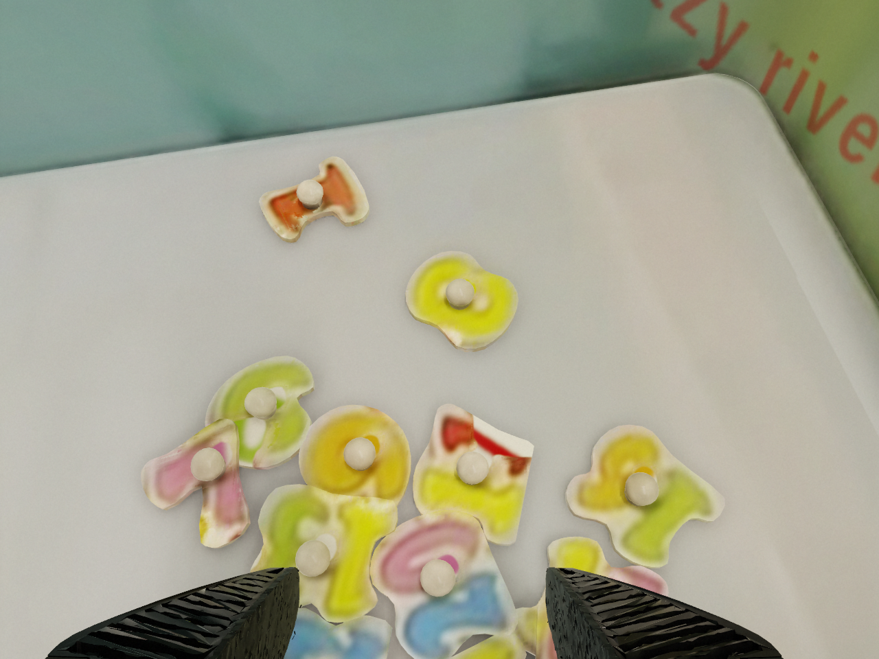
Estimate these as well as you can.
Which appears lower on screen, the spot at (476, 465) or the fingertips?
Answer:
The fingertips
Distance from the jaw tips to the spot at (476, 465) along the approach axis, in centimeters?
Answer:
8.5
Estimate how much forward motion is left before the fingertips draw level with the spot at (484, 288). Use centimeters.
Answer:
13.8
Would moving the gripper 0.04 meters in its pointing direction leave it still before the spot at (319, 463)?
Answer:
Yep
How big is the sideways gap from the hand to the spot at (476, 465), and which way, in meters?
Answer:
0.017 to the right
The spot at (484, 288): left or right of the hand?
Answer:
right
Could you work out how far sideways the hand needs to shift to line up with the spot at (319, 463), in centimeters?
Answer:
4.0 to the left
